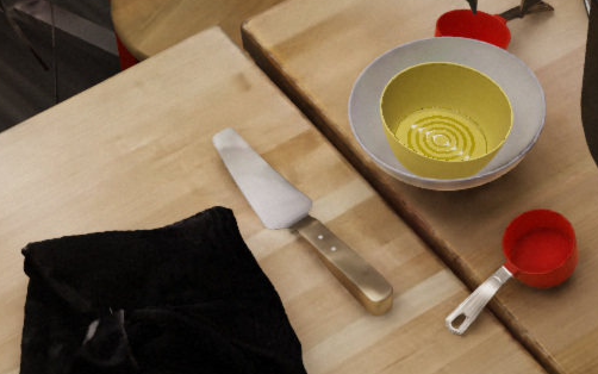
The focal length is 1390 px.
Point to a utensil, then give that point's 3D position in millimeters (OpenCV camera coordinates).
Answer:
[272, 192], at (-25, 5, 1290)

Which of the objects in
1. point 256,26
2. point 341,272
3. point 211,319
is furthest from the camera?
point 256,26

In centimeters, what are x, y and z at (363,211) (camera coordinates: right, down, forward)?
(5.9, 2.2, 127.1)

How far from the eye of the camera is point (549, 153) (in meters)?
1.297

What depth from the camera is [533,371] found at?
1.150 m

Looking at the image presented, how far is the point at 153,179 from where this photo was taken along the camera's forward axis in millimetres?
1314

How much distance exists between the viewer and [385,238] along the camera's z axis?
1249mm

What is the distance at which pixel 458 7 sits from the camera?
1.431m

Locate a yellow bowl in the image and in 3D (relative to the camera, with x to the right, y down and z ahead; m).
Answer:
(422,111), at (0.115, -0.070, 1.299)

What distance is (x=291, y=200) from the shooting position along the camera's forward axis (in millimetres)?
1283

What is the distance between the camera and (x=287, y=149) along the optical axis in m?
1.326

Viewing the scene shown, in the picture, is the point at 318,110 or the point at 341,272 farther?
the point at 318,110

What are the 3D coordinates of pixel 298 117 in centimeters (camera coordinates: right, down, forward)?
(-0.1, -6.8, 135.1)

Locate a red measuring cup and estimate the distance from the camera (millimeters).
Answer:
[525,242], 1221 millimeters

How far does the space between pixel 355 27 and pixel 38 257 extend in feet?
1.415

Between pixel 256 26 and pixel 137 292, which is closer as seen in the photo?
pixel 137 292

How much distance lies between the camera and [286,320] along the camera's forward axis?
45.11 inches

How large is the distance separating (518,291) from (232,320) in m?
0.255

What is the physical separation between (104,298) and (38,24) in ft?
5.413

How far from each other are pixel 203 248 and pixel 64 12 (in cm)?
161.7
